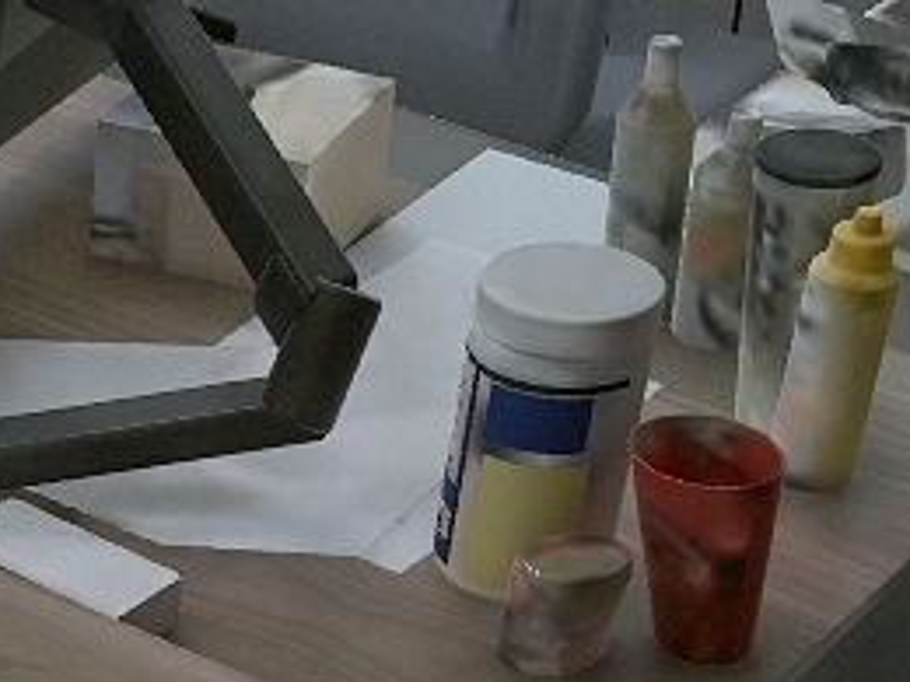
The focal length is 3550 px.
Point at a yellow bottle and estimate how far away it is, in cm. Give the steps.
Location: (810, 435)
Edge pixels: (795, 338), (881, 360)
Span in the image = √((881 - 795)² + (360 - 338)²) = 89 px
True span ≈ 5.5 cm
Depth = focal length × true span / span in the image = 3550 × 5.5 / 89 = 219.4 cm
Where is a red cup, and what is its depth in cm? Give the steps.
Location: (694, 585)
Edge pixels: (708, 417), (708, 663)
Span in the image = 663 - 417 = 246 px
True span ≈ 14.5 cm
Depth = focal length × true span / span in the image = 3550 × 14.5 / 246 = 209.2 cm
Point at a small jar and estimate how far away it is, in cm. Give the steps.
Location: (572, 613)
Edge pixels: (538, 674), (584, 535)
Span in the image = √((584 - 538)² + (674 - 535)²) = 146 px
True span ≈ 8.5 cm
Depth = focal length × true span / span in the image = 3550 × 8.5 / 146 = 206.7 cm
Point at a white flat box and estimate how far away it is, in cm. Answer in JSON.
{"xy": [68, 571], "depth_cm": 208.0}
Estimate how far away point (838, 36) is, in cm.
270.6
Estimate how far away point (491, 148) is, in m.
2.676
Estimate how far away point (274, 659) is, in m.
2.073
